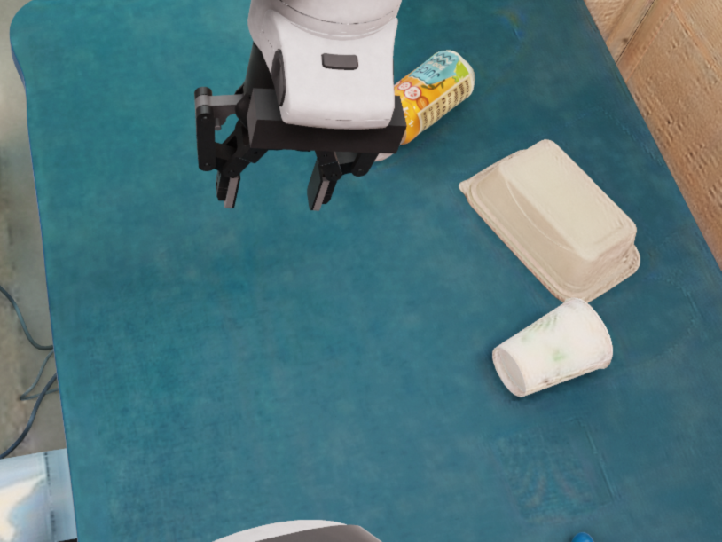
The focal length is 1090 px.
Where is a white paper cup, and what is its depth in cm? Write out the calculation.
Pixel: (545, 350)
Edge pixels: (506, 387), (602, 322)
Apparent span = sqrt((602 - 506)**2 + (387 - 322)**2) = 116 px
True span ~ 11.0 cm
Depth = focal length * true span / apparent span = 1090 * 11.0 / 116 = 103.4 cm
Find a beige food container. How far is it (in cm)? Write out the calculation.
Pixel: (546, 200)
Edge pixels: (500, 160), (617, 284)
Apparent span = sqrt((617 - 500)**2 + (284 - 160)**2) = 170 px
True span ~ 17.6 cm
Depth = focal length * true span / apparent span = 1090 * 17.6 / 170 = 112.8 cm
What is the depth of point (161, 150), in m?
1.154
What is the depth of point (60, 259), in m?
1.063
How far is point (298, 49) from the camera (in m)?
0.620
